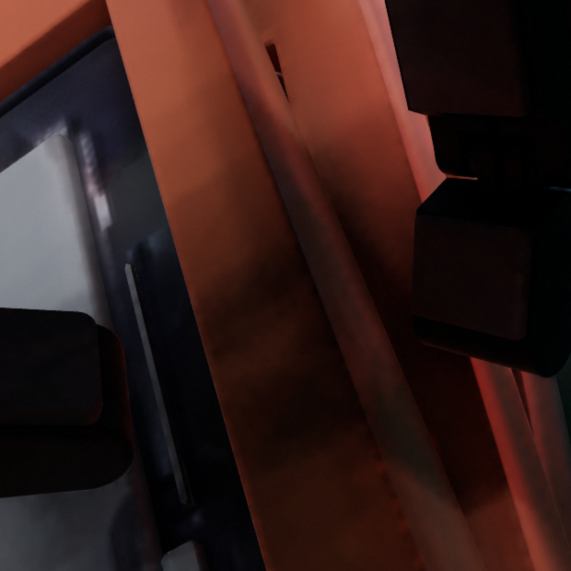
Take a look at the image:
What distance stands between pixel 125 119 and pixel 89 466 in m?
0.109

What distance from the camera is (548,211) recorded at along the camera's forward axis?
16.0 cm

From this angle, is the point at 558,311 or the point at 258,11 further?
the point at 258,11

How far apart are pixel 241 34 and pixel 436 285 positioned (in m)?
0.095

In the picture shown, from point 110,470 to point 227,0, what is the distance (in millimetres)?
136

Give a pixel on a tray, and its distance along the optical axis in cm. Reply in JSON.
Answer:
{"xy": [250, 179], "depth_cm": 18.9}

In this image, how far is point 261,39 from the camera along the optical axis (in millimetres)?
254

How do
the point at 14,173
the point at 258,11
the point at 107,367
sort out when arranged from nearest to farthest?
the point at 107,367
the point at 14,173
the point at 258,11

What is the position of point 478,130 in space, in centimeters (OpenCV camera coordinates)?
(3.4, -2.7, 16.9)

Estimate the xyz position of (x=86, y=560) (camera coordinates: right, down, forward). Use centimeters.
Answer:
(-3.7, 5.1, 18.1)

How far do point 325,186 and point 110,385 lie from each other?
0.089 m

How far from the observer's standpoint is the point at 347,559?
147mm

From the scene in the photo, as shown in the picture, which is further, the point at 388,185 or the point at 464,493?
the point at 388,185

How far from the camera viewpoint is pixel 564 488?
0.224 metres

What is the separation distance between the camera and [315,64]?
24.2 cm

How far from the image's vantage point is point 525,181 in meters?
0.167

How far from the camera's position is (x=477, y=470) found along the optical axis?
0.588 feet

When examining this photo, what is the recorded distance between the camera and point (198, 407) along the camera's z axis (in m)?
0.188
